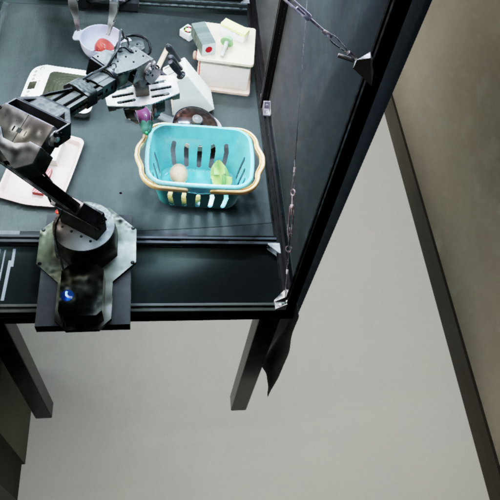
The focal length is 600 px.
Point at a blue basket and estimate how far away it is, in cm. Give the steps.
Position in the image: (239, 141)
Edge pixels: (135, 161), (263, 170)
Span in pixels = √((263 - 135)² + (170 - 161)²) = 128 px
Physical span ≈ 28.4 cm
Distance from the camera = focal length × physical span / span in pixels = 600 × 28.4 / 128 = 133.1 cm
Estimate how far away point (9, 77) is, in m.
1.583
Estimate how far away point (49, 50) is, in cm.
165.8
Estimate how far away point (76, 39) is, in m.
1.620
